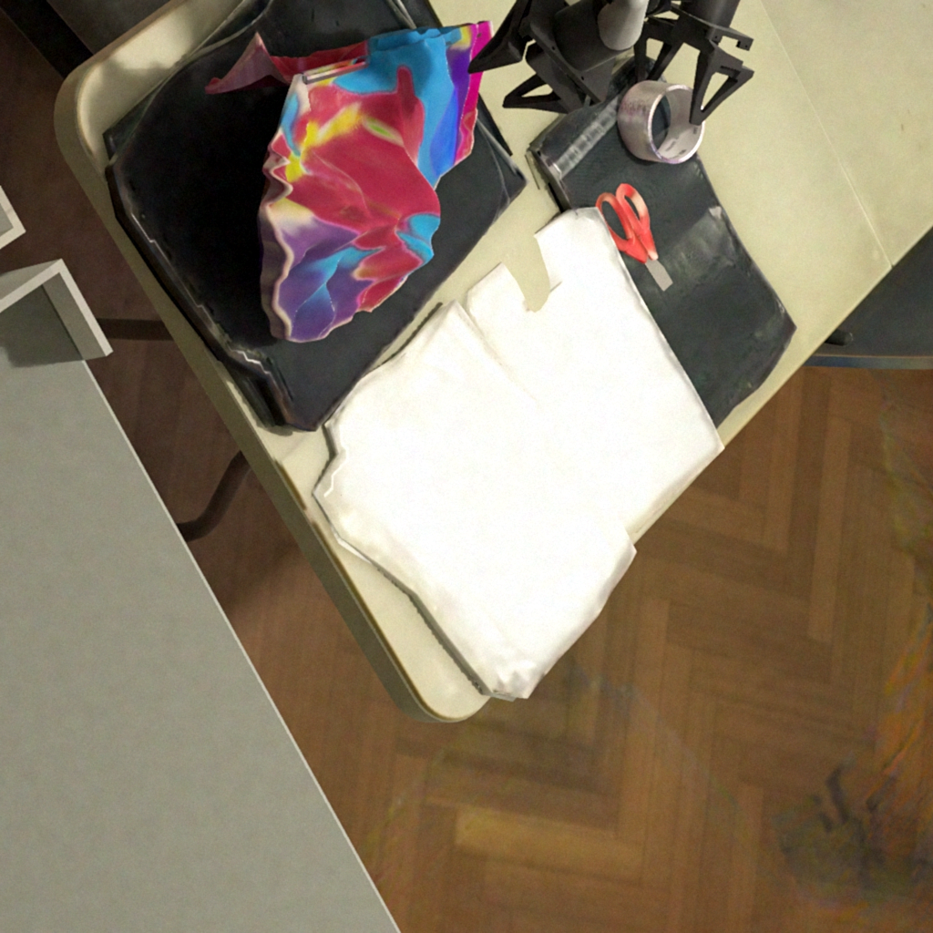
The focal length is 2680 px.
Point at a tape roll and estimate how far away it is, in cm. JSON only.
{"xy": [640, 97], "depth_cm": 278.7}
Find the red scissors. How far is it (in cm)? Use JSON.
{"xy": [643, 240], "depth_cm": 281.9}
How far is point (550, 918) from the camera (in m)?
3.644
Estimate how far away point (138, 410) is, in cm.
326.8
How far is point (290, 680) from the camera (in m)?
3.386
